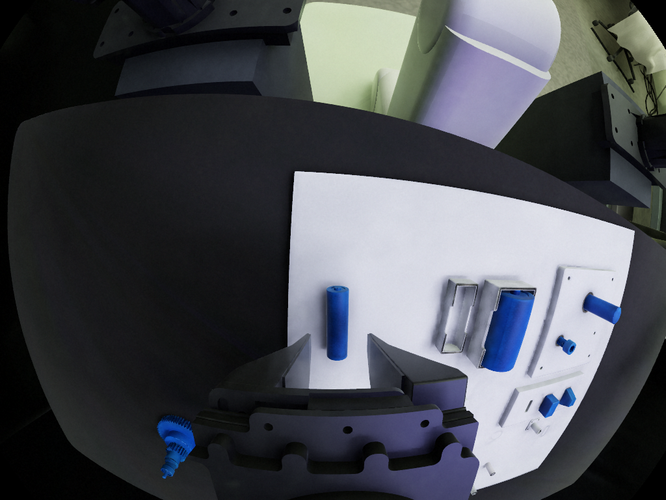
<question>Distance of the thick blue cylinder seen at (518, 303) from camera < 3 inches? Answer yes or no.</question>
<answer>no</answer>
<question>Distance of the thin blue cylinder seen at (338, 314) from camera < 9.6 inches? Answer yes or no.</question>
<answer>yes</answer>
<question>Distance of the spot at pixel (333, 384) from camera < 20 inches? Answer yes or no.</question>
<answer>yes</answer>
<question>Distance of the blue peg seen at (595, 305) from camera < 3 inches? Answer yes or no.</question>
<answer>no</answer>
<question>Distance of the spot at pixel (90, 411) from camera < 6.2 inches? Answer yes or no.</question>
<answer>no</answer>
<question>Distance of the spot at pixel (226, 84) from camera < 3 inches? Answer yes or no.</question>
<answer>no</answer>
